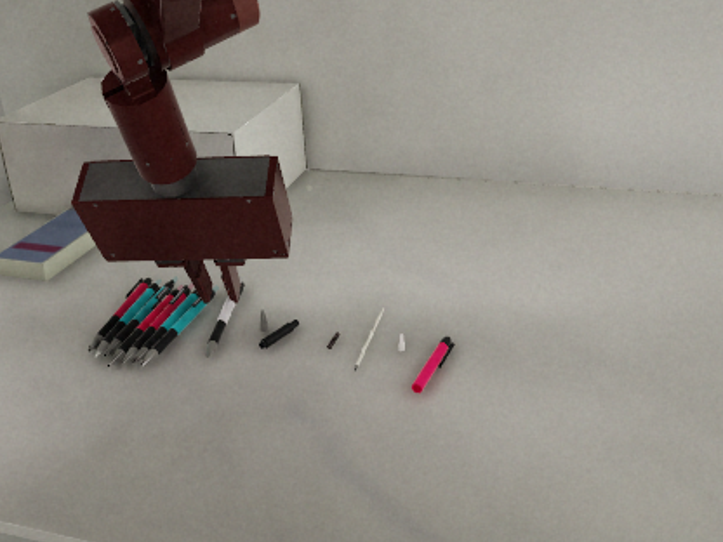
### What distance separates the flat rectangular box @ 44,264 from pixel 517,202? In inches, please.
21.9 inches.

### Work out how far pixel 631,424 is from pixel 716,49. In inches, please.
20.4 inches.

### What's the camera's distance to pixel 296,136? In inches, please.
43.7 inches.

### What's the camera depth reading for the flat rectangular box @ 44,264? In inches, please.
34.8 inches.

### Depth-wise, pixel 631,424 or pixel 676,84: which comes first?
Pixel 631,424.

